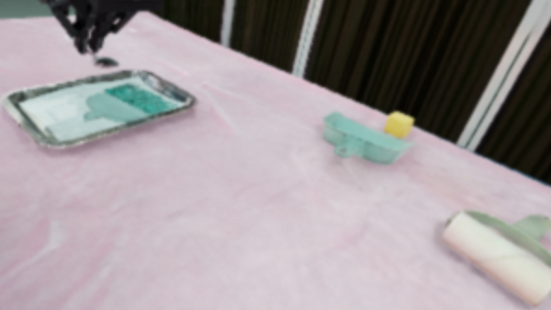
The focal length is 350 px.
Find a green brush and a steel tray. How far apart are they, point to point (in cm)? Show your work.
Green brush: at (125, 97), depth: about 59.1 cm
Steel tray: at (8, 103), depth: about 50.1 cm
Offset in the image plane: about 13.7 cm
Depth offset = 59.1 - 50.1 = 9.0 cm
Total distance = sqrt(offset in the image plane^2 + depth offset^2) = sqrt(13.7^2 + 9.0^2) = 16.4 cm
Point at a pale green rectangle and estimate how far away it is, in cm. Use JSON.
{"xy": [65, 119], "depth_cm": 49.7}
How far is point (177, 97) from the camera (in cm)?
62.8
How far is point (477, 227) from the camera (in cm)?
38.3
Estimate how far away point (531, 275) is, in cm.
34.1
